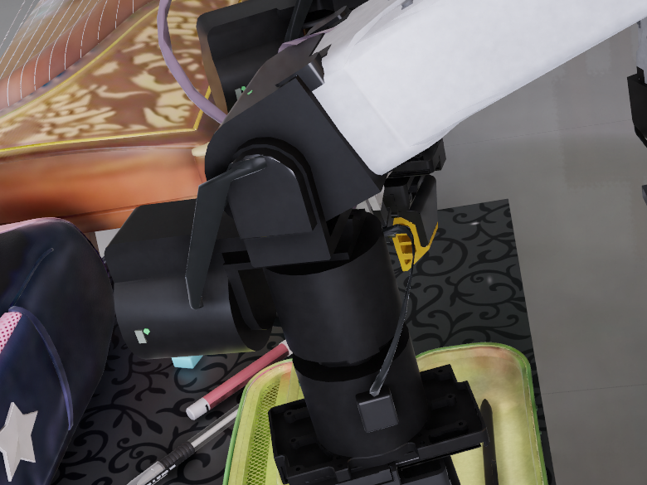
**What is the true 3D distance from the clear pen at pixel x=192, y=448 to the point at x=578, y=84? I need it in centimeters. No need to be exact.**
approximately 168 centimeters

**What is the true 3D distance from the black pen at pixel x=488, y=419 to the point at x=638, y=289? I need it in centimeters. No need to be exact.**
approximately 94 centimeters

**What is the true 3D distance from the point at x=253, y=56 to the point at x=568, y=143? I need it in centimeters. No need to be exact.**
approximately 147 centimeters

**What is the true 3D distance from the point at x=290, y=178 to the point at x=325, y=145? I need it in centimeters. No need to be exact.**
approximately 2 centimeters

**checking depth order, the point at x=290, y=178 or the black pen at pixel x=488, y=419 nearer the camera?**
the point at x=290, y=178

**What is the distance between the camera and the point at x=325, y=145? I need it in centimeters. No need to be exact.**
approximately 45 centimeters

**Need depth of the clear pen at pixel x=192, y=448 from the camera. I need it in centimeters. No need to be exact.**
approximately 86 centimeters

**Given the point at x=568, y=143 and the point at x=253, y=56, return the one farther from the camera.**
the point at x=568, y=143

